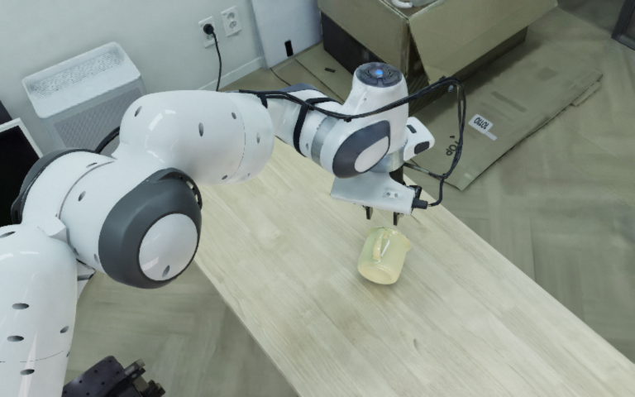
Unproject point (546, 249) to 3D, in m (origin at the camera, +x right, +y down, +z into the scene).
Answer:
(0.783, 0.174, 2.094)

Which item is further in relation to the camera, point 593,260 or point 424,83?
point 424,83

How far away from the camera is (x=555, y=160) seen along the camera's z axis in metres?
2.33

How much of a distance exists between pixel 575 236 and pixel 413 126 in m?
1.34

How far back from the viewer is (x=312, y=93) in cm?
92.8

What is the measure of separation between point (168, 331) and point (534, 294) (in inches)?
48.73

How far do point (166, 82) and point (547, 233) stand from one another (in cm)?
161.0

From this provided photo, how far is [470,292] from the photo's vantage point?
124.2 cm

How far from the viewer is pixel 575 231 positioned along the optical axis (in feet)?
6.99

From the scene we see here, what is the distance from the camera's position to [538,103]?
251.3cm

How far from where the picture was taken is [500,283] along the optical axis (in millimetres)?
1250

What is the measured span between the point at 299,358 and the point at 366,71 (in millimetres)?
582

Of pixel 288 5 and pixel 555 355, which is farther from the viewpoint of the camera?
pixel 288 5

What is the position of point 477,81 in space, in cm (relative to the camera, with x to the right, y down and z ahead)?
(68.7, -50.2, 262.5)

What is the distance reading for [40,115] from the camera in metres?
1.96

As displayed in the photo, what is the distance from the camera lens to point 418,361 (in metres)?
1.16

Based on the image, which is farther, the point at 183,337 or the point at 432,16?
the point at 432,16
